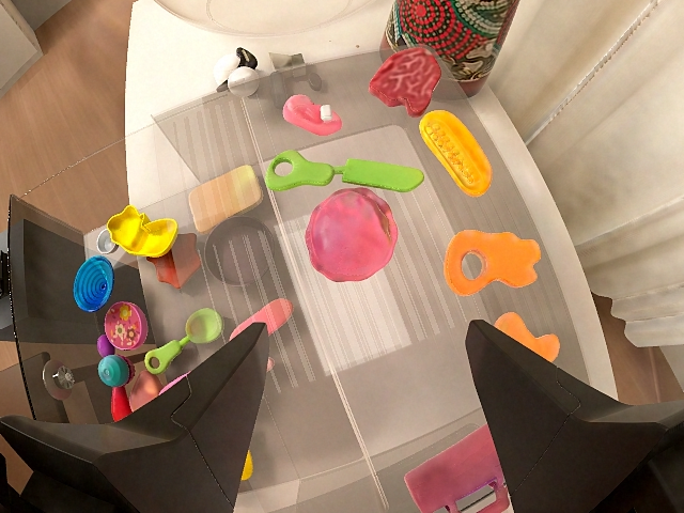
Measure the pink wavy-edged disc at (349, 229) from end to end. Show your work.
Real span ≈ 5.5 cm
Edges: (339, 190), (363, 279)
Apparent span = √((363 − 339)² + (279 − 190)²) = 92 px
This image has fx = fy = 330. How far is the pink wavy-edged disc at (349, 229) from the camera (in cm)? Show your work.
Depth = focal length × real span ÷ apparent span = 330 × 5.5 ÷ 92 = 19.7 cm
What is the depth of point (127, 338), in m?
0.269
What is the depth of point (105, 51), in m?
1.171
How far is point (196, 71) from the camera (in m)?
0.370
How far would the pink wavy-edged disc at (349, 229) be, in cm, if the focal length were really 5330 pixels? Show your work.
Depth = focal length × real span ÷ apparent span = 5330 × 5.5 ÷ 92 = 318.6 cm
